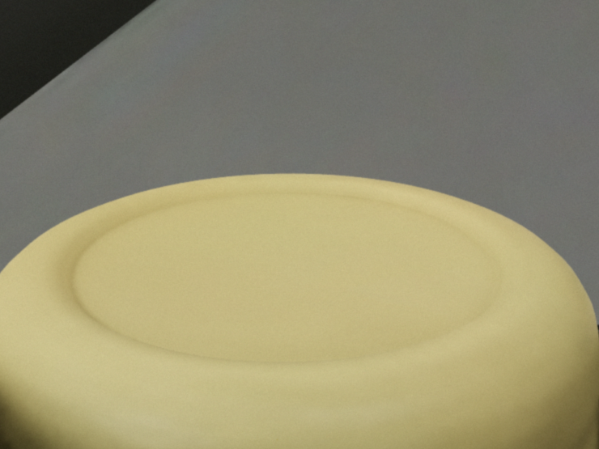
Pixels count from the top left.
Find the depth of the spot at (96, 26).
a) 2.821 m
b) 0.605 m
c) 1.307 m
c
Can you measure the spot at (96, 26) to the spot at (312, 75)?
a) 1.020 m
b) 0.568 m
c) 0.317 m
a
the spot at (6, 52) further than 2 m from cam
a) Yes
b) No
b
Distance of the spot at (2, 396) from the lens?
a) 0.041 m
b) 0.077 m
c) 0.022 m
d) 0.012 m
b
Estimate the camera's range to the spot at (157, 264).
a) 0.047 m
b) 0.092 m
b
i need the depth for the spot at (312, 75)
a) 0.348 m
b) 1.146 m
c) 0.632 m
a
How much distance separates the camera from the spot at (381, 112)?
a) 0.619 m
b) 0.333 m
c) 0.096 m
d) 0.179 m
b
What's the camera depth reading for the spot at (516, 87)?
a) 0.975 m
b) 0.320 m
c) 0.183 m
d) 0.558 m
b
